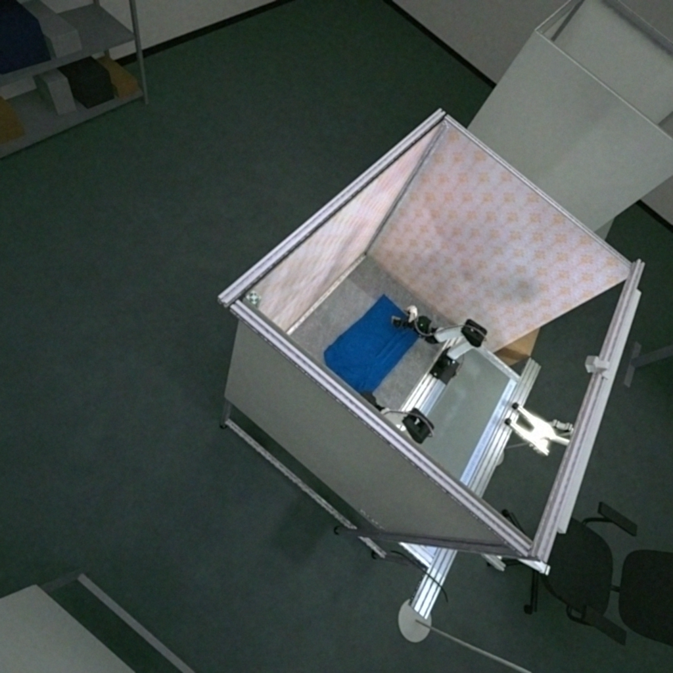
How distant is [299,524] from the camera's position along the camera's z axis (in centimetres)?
245.4

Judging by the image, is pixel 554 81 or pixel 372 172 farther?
pixel 554 81

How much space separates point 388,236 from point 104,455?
82.01 inches

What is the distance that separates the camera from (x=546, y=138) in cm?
242.7

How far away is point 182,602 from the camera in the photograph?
6.982 feet

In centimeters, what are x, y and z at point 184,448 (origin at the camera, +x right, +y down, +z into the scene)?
(-93.6, 68.9, 242.9)

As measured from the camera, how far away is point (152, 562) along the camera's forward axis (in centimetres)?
215.7

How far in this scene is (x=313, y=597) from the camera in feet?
7.61

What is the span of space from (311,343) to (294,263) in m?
0.89

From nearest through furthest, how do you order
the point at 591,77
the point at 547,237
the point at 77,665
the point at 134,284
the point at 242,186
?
1. the point at 77,665
2. the point at 547,237
3. the point at 591,77
4. the point at 134,284
5. the point at 242,186

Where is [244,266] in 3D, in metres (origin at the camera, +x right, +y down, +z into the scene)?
(-0.711, -0.543, 3.063)

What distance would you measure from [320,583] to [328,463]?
3.925 feet

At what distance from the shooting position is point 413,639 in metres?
2.38

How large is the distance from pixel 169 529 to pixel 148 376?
36.46 inches

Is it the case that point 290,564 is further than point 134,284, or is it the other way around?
point 134,284

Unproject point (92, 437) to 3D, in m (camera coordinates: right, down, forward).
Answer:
(-1.426, 0.589, 2.306)

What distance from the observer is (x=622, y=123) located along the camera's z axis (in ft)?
7.12

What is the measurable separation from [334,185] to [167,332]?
205.8cm

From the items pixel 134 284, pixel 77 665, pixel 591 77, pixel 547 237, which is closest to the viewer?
pixel 77 665

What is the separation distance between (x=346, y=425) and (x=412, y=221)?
4.334 ft

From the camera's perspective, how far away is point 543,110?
92.02 inches

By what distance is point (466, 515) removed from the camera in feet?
3.82
